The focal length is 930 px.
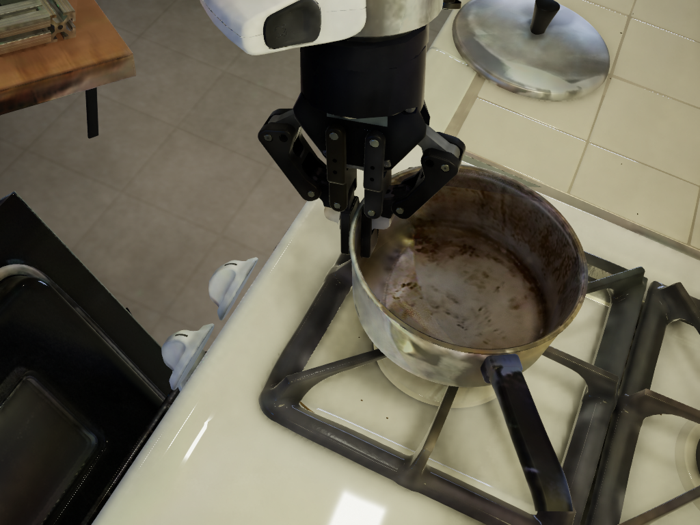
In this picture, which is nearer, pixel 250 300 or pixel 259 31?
pixel 259 31

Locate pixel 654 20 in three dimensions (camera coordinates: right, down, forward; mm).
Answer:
(324, -258, 988)

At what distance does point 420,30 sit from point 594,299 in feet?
1.087

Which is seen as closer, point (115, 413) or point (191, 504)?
point (191, 504)

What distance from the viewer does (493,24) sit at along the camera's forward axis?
90.6 cm

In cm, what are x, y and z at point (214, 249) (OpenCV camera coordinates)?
(-27.3, -2.5, 186.6)

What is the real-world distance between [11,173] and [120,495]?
4.863ft

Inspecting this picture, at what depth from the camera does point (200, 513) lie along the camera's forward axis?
0.572 metres

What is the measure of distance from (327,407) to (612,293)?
0.253m

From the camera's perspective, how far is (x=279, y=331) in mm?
668

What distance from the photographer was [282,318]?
2.216 feet

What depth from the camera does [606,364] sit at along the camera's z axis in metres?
0.692

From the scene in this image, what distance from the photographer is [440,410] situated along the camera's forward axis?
61.4 cm

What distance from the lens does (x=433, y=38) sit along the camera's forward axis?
7.972 feet

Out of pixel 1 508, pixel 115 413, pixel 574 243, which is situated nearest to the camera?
pixel 574 243

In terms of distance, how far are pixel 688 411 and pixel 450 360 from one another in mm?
193

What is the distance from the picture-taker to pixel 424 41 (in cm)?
52.4
